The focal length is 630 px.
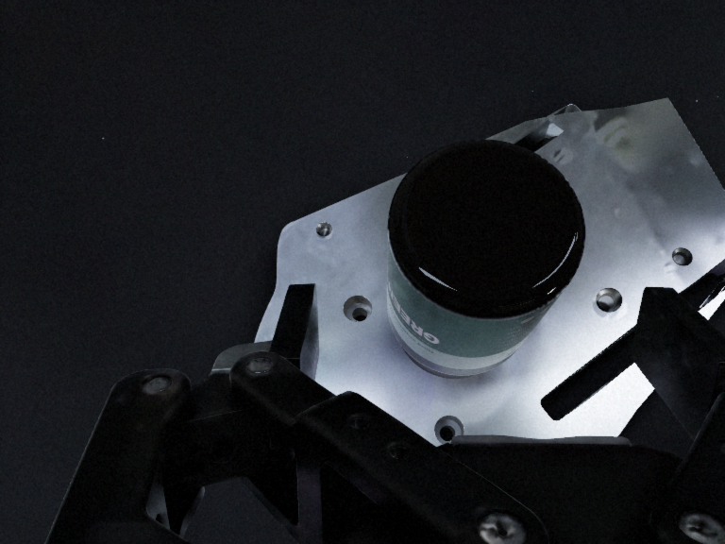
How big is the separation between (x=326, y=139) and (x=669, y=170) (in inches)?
7.46

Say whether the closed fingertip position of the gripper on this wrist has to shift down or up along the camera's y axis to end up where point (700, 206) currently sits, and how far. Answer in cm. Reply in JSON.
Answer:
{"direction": "up", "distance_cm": 4.1}

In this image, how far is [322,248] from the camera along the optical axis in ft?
1.060

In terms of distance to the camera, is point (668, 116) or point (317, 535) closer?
point (317, 535)

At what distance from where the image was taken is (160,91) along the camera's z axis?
390 millimetres

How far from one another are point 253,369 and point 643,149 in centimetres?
29.0

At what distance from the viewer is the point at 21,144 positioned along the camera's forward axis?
379 millimetres

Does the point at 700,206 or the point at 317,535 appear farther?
the point at 700,206

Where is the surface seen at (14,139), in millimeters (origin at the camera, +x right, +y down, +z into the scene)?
(-209, -80, 381)

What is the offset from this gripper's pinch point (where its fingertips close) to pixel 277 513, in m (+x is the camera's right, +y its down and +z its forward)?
(-0.047, 0.038, -0.060)

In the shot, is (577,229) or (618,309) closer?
(577,229)

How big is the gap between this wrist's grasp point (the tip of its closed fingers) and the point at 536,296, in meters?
0.025

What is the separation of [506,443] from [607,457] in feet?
0.052

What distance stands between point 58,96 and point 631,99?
0.349m

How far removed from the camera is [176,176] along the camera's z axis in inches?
14.47

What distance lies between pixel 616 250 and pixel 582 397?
2.96 inches

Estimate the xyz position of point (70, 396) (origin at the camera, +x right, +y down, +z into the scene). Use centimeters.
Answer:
(-14.9, 6.3, 32.2)

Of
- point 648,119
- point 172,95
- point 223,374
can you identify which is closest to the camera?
point 223,374

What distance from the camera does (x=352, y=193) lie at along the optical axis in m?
0.360

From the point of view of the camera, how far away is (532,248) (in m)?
0.196

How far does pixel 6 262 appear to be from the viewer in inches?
13.82

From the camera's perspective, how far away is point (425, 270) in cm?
19.4

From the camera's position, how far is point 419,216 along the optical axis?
20.1cm

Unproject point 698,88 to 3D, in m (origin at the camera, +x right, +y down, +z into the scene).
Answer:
(0.201, -0.110, 0.378)

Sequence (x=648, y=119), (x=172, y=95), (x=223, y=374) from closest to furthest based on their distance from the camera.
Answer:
(x=223, y=374) < (x=648, y=119) < (x=172, y=95)

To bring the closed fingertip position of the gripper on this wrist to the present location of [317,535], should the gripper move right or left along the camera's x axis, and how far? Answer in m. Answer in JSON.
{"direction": "left", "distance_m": 0.038}

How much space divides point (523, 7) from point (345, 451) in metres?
0.383
